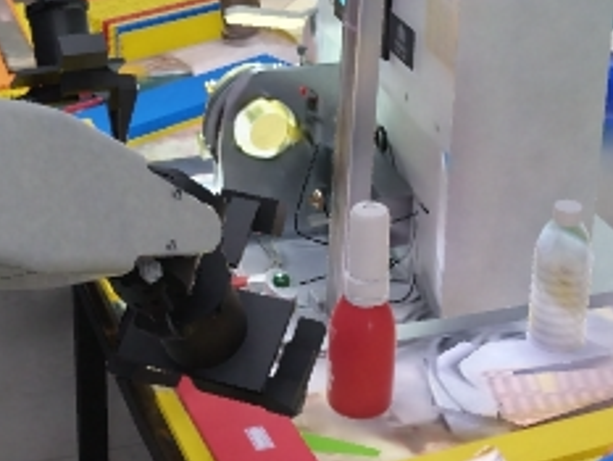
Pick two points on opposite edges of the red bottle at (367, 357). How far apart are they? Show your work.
Real size ≈ 5.8 cm
Endpoints: (326, 355), (394, 359)
Size in pixels = sqrt((394 - 326)^2 + (359 - 355)^2) = 68 px
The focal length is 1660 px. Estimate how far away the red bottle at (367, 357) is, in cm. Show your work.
Distance from the camera = focal length * real size / size in pixels = 1660 * 5.8 / 68 = 141.6 cm
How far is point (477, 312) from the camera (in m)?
1.559
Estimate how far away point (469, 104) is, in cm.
147.0
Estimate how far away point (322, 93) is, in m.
1.640
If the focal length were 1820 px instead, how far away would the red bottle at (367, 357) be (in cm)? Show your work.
Distance from the camera = focal length * real size / size in pixels = 1820 * 5.8 / 68 = 155.2 cm
